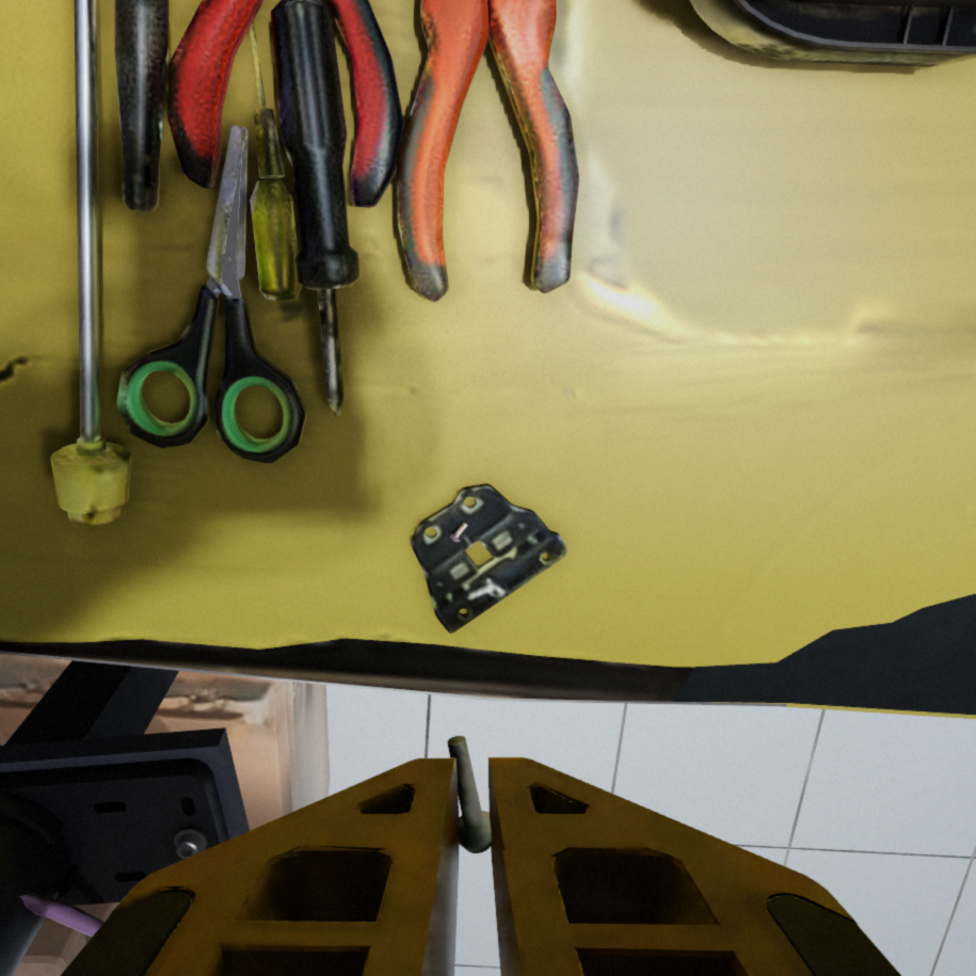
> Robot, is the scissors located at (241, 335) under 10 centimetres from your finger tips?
no
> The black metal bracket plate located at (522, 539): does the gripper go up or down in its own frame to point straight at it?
To aim directly at the black metal bracket plate located at (522, 539), the end effector must shift, in its own frame, down.
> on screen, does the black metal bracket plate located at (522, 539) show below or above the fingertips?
In the frame, the black metal bracket plate located at (522, 539) is above the fingertips.
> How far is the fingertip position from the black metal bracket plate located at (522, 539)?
About 21.8 centimetres.
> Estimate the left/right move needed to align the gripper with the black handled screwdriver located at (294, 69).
Looks like 5.7 centimetres to the left.
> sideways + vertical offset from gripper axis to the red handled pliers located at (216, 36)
8.4 centimetres to the left and 10.9 centimetres up to line up with the red handled pliers located at (216, 36).
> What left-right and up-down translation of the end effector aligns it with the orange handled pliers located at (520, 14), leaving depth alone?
It needs 1.5 centimetres to the right and 11.4 centimetres up.
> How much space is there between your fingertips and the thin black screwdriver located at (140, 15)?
My estimate: 25.0 centimetres.
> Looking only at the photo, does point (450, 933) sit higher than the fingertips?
No.
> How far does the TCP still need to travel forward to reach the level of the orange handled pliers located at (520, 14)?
Estimated 20.1 centimetres.
